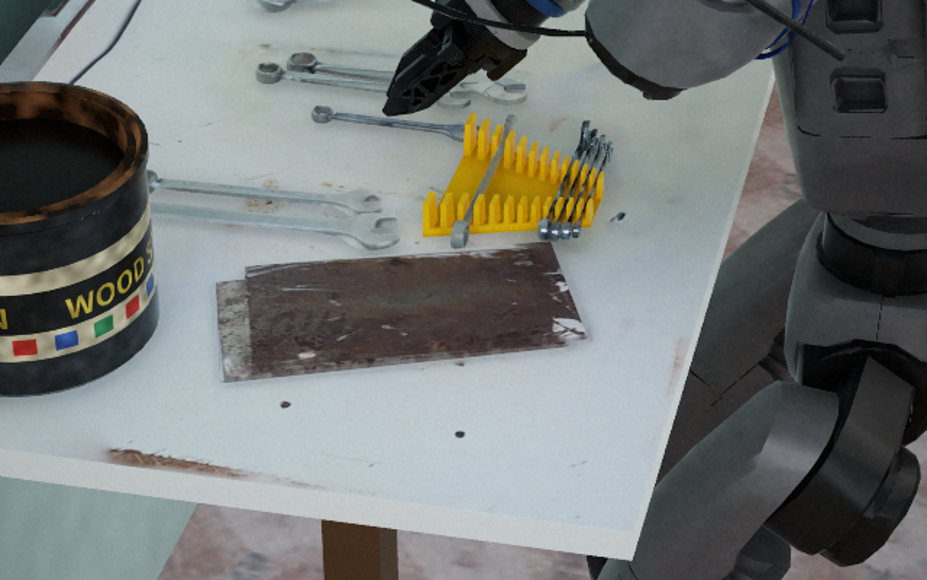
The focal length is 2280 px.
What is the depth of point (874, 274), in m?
1.450
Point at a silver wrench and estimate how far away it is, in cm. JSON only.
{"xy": [328, 113], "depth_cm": 153.5}
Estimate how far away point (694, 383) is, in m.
1.681
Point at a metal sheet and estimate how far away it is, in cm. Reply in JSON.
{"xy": [235, 331], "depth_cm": 133.7}
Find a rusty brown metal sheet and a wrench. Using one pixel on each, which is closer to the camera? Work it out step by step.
Rusty brown metal sheet: pixel (536, 293), depth ≈ 136.2 cm
Wrench: pixel (315, 65), depth ≈ 158.7 cm
Depths: 136.2 < 158.7
Closer: rusty brown metal sheet
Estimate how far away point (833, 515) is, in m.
1.420
